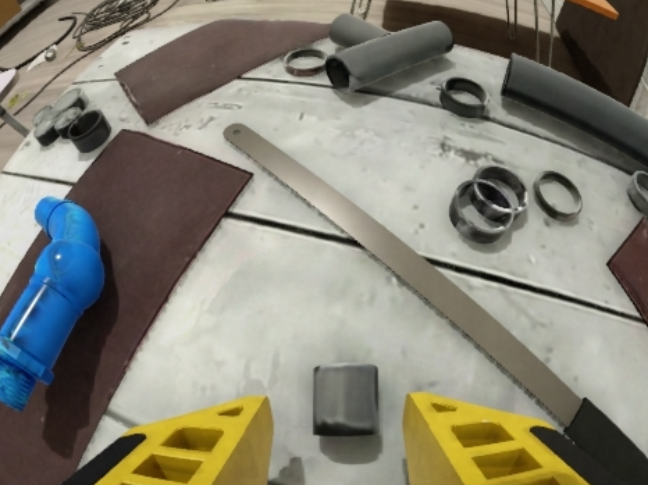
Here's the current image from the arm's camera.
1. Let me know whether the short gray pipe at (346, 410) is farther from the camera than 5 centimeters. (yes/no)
yes
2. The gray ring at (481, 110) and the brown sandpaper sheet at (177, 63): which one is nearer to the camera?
the gray ring
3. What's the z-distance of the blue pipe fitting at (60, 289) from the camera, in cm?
about 11.0 centimeters
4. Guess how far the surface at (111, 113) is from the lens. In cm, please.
about 20.9 centimeters
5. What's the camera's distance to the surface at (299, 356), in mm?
about 126 millimeters
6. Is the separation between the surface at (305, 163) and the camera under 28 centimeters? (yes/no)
yes
